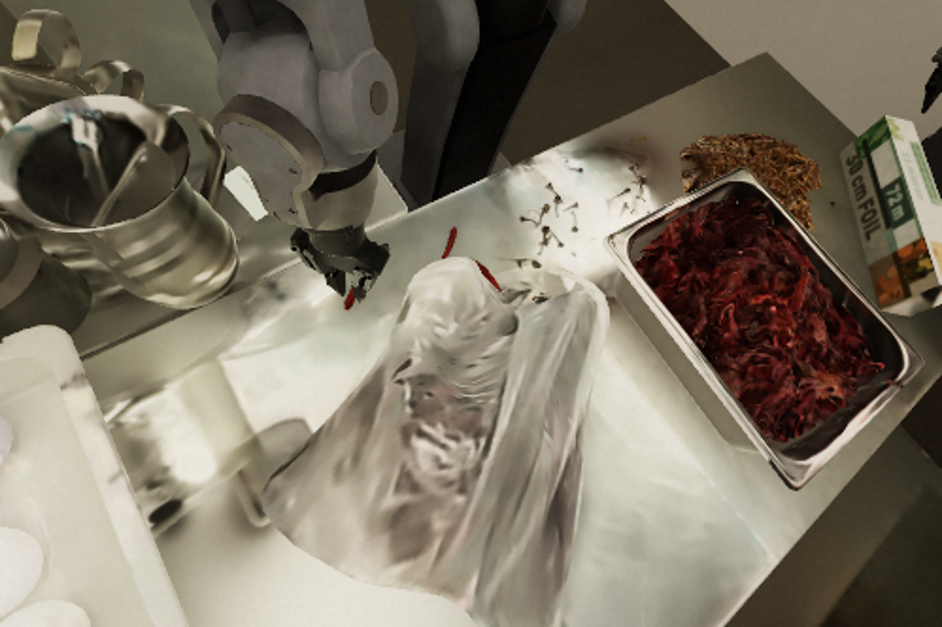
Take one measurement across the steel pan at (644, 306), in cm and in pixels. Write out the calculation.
Actual span ≈ 33.4 cm
Edges: (652, 211), (855, 434)
Span in the image = √((855 − 652)² + (434 − 211)²) = 302 px
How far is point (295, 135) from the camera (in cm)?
25.3
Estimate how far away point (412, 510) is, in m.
0.38
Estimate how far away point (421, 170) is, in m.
1.08
